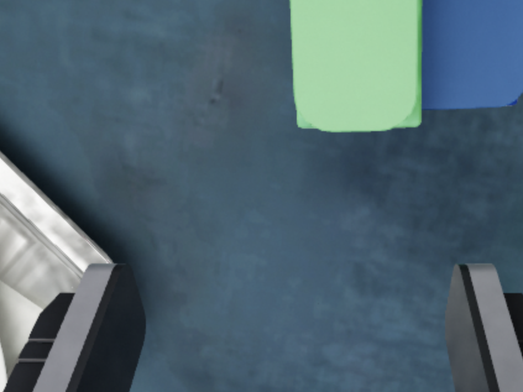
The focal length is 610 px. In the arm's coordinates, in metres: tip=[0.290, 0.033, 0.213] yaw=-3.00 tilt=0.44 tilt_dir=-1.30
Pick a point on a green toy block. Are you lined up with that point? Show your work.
Green toy block: at (335, 15)
Where the gripper would land: (329, 166)
Error right in the picture: about 0.007 m
Error up in the picture: about 0.055 m
Picture right, in the arm's axes = (cos(yaw), sin(yaw)) = (cos(-3.00), sin(-3.00)) = (-0.990, -0.141)
Picture up, in the arm's axes = (-sin(yaw), cos(yaw)) = (0.141, -0.990)
Move = error right * picture right + error up * picture up = 0.007 * (-0.990, -0.141) + 0.055 * (0.141, -0.990) = (0.001, -0.055) m
Goal = tip + move = (0.290, 0.033) + (0.001, -0.055) = (0.291, -0.022) m
Length of the move = sqrt(0.001^2 + (-0.055)^2) = 0.055 m
Lined up (within 0.02 m)? 0.055 >= 0.02, so no
